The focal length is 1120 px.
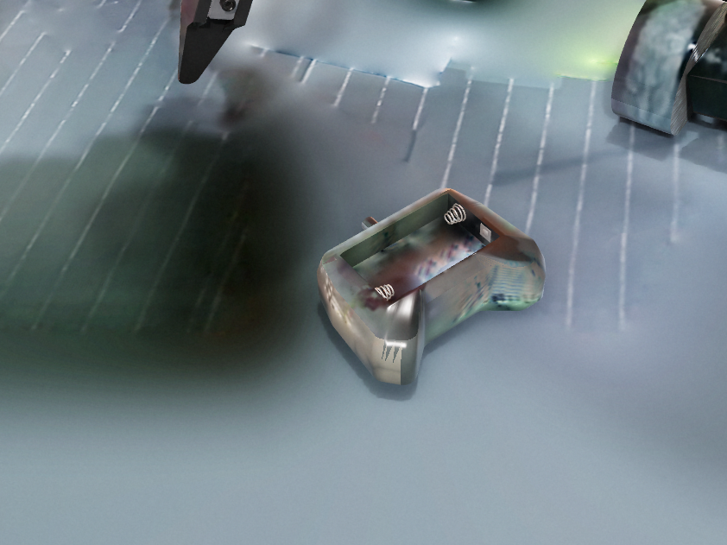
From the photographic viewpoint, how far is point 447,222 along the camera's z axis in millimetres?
446

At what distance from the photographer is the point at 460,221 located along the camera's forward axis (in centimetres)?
44.6

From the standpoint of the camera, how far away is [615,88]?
492 mm

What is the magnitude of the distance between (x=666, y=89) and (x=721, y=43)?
2.9cm

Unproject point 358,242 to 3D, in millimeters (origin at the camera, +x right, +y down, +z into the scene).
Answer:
(-2, -12, 431)

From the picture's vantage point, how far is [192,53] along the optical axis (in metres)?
0.40

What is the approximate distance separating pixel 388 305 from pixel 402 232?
0.152 feet

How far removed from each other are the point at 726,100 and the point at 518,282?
133 mm

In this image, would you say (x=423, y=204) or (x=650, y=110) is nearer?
(x=423, y=204)

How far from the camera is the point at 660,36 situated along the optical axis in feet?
1.56

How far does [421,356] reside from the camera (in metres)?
0.43

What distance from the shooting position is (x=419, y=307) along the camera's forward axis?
1.347 feet

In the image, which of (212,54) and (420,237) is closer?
(212,54)

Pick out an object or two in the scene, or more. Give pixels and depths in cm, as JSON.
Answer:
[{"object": "dark hollow casing", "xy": [420, 255], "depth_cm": 44.1}]

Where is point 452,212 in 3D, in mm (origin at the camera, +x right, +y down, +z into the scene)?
(36, -24, 452)

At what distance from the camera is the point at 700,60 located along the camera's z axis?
0.47m

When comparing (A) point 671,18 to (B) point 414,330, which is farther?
(A) point 671,18

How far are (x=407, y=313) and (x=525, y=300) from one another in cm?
5.6
